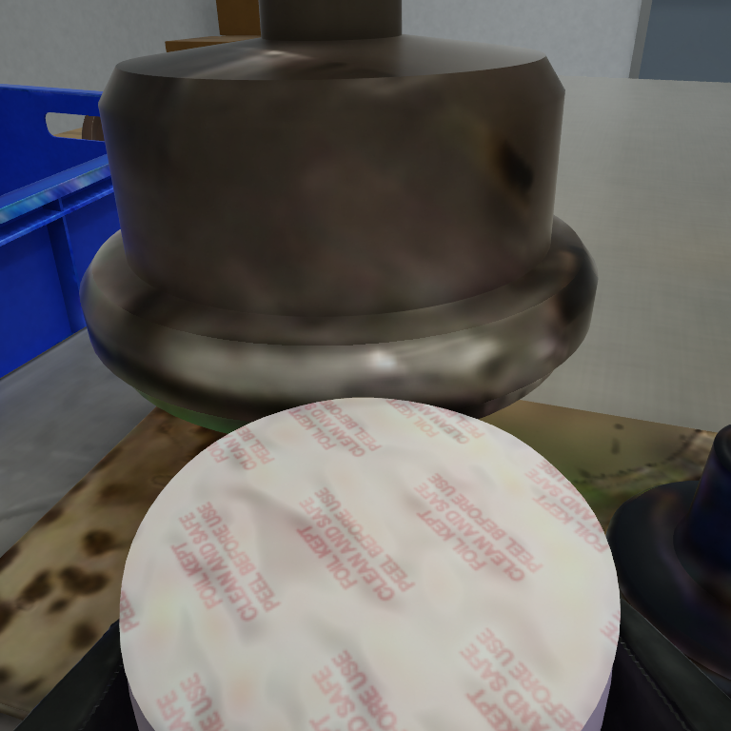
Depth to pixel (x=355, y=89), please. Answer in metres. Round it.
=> about 0.11 metres
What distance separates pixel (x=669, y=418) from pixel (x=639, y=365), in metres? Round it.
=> about 0.05 metres
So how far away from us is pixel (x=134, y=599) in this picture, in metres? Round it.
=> about 0.08 metres
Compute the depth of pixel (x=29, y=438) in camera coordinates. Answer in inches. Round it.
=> about 11 inches
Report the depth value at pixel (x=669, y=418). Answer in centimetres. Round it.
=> about 28 centimetres
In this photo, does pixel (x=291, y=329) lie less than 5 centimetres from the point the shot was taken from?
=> no
